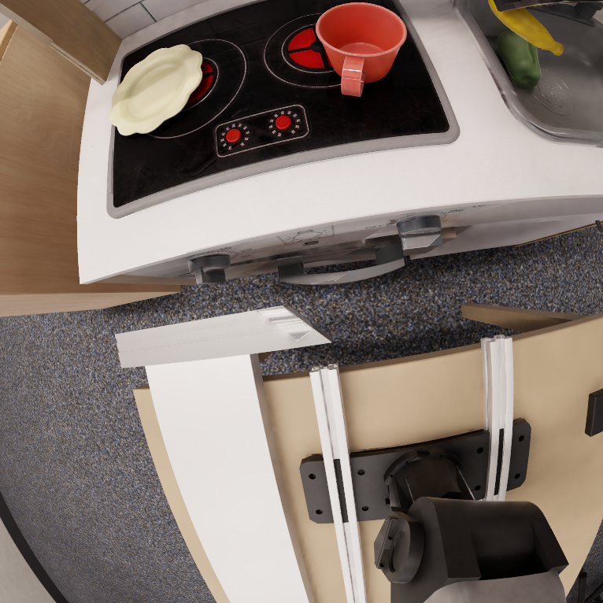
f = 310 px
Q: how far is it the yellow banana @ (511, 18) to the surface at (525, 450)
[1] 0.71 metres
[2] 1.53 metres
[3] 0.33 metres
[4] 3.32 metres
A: [3]
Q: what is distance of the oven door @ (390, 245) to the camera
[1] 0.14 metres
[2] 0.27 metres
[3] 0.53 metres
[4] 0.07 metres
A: [2]
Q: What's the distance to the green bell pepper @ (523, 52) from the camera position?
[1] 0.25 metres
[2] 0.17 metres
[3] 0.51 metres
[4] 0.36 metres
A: [2]
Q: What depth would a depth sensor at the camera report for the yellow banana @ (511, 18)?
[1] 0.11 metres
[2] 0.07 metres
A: [1]
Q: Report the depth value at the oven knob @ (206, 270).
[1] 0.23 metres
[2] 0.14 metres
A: [1]
